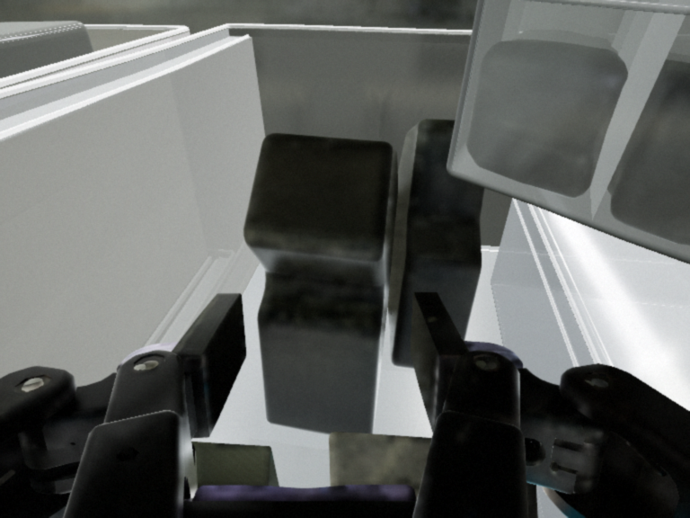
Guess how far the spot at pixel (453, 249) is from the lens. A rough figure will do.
0.16 metres

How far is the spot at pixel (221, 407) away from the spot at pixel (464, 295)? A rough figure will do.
0.10 metres

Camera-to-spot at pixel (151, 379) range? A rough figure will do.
0.08 metres

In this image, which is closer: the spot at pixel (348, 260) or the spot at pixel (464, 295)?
the spot at pixel (348, 260)

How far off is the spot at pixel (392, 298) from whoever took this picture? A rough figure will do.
0.20 metres

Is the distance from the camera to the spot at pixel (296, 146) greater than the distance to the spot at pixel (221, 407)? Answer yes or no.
yes

